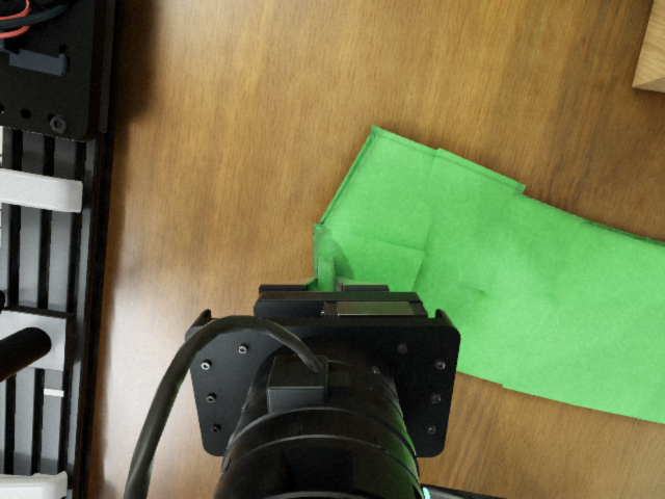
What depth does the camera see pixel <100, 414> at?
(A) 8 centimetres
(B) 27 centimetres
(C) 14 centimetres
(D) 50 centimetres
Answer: (B) 27 centimetres
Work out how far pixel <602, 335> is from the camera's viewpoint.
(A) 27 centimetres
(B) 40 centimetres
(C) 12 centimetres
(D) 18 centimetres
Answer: (A) 27 centimetres
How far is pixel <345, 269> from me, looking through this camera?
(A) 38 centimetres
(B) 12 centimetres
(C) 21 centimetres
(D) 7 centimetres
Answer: (C) 21 centimetres
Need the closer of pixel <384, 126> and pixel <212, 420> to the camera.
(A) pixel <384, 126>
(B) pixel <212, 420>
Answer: (B) pixel <212, 420>
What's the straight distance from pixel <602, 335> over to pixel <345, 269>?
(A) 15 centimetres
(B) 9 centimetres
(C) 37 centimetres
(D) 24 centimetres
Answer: (D) 24 centimetres
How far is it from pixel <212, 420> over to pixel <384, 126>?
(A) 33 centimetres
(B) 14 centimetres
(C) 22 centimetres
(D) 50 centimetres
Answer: (C) 22 centimetres
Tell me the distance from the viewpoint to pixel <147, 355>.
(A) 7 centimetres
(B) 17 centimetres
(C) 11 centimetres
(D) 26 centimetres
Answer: (D) 26 centimetres
